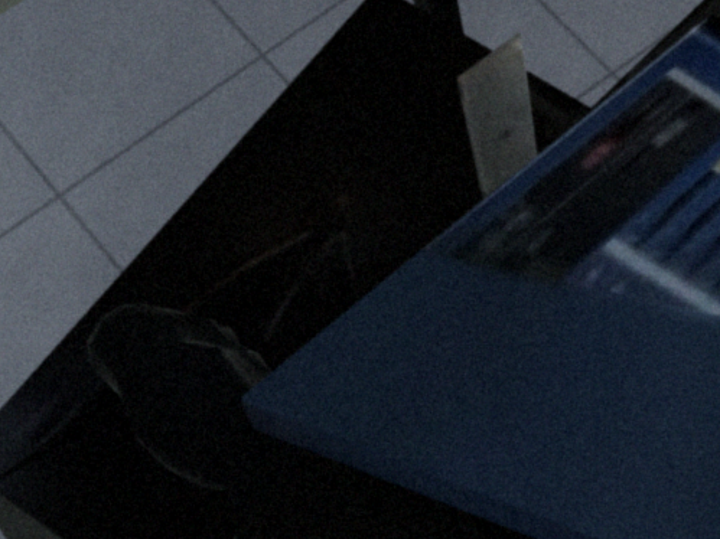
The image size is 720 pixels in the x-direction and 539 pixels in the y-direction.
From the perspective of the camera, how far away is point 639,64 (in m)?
2.685

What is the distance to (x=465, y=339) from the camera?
2.299 meters

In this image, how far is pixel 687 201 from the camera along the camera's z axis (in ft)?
7.654

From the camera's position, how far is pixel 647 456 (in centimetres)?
222.3

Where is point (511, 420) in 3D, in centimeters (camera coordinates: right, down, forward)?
(12.5, 12.4, 225.6)

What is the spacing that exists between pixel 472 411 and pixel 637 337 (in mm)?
151

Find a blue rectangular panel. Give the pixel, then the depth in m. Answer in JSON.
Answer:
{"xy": [624, 363], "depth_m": 2.266}

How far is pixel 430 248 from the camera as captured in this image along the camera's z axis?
2346 millimetres

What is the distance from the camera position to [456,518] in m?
2.279

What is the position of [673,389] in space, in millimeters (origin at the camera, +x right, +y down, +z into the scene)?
(257, 99, 2248)

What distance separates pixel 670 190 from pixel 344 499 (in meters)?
0.384

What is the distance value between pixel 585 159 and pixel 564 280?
0.394 ft

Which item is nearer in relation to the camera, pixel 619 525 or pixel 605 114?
pixel 619 525

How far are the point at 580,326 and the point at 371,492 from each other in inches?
8.84

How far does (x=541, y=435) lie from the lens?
2245 millimetres

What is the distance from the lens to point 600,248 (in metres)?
2.322
